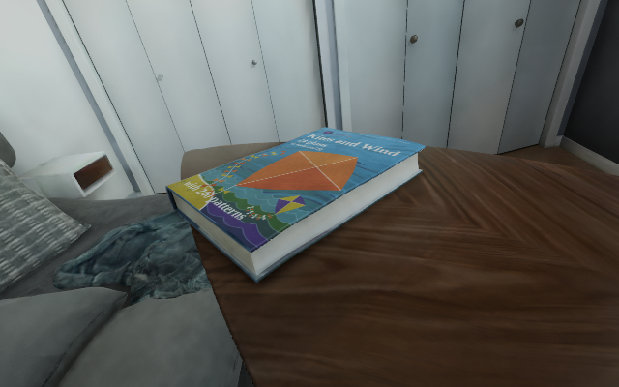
- Work out whether the book at (x=337, y=167) or the spot at (x=69, y=374) is the more distant one. Use a full sentence.
- Depth comparison of the book at (x=337, y=167) and the spot at (x=69, y=374): the farther is the spot at (x=69, y=374).
- depth from camera for the spot at (x=71, y=242)
I need it in centimetres. Use a full sentence.
- Relative to the camera, the spot at (x=71, y=242) sits at a depth of 116.2 centimetres.
- between the spot at (x=444, y=161) and the spot at (x=1, y=187) which is further from camera
Use a full sentence.
- Given the spot at (x=444, y=161) and the spot at (x=1, y=187), the farther one from the lens is the spot at (x=1, y=187).
- How far apart are the book at (x=337, y=167) and the spot at (x=444, y=161) in real space, point to point in centimetres? Use a full sentence.
- Measured in 3D, the distance from the book at (x=337, y=167) to the spot at (x=444, y=161) is 15.7 centimetres.
